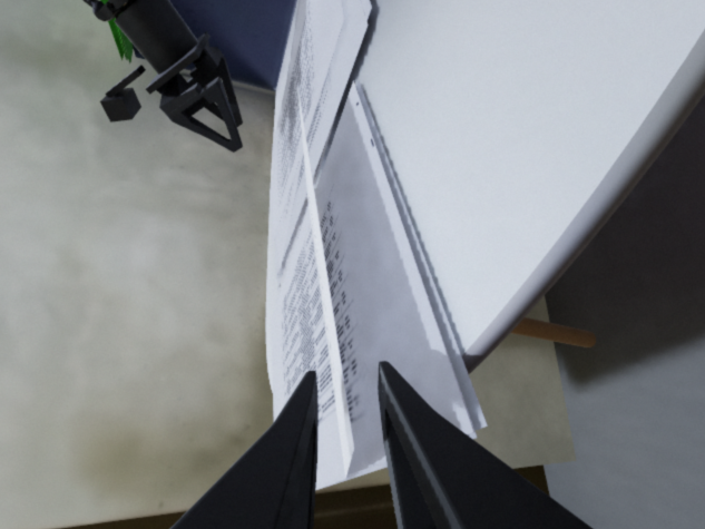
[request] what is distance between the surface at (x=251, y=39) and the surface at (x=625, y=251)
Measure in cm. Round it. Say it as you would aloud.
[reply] Eighty-five centimetres.
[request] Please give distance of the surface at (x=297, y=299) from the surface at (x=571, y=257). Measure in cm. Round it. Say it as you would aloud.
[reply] Twenty-five centimetres.
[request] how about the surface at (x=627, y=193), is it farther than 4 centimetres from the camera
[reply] Yep.
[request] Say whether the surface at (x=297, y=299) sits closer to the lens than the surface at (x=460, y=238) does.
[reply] Nope.
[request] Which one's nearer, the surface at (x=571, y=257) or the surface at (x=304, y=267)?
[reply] The surface at (x=571, y=257).
